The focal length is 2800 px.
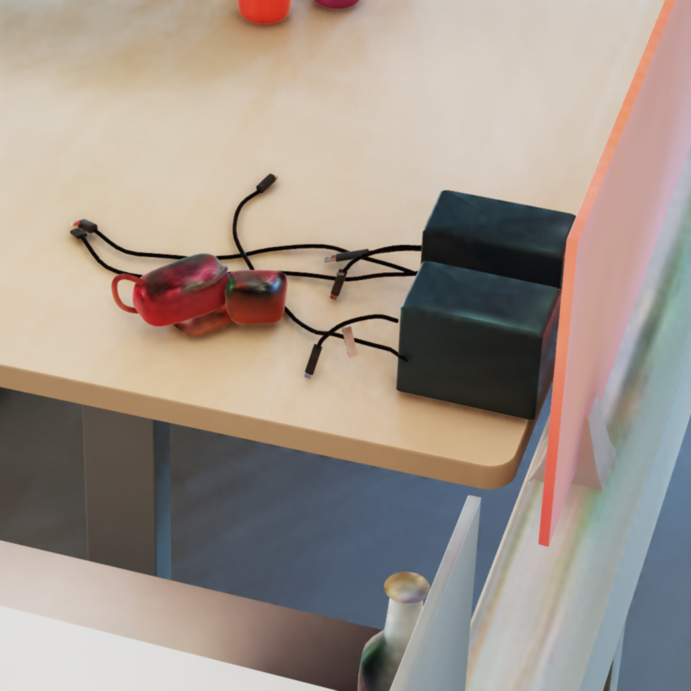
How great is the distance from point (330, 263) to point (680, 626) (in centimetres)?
90.5

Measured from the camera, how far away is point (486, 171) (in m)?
2.857

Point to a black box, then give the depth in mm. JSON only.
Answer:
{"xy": [474, 319], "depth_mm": 2498}

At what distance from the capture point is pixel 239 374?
2588 mm

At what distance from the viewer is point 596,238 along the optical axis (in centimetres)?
221.6

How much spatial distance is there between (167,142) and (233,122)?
3.04 inches

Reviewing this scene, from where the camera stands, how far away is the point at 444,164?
286.4 centimetres

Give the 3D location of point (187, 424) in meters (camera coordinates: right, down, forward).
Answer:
(-0.144, 0.072, 2.566)

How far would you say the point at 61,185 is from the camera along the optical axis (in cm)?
281.4

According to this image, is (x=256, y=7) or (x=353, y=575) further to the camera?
(x=353, y=575)

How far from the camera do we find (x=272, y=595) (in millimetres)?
3427

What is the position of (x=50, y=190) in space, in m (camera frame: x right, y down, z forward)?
(-0.296, -0.155, 2.807)

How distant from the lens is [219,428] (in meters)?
2.559

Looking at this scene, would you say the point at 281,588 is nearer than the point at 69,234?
No

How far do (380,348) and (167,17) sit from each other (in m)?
0.663

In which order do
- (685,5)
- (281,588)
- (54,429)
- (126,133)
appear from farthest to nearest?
(54,429)
(281,588)
(126,133)
(685,5)

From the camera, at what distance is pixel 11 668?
225.5 cm

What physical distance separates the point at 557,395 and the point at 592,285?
0.329 ft
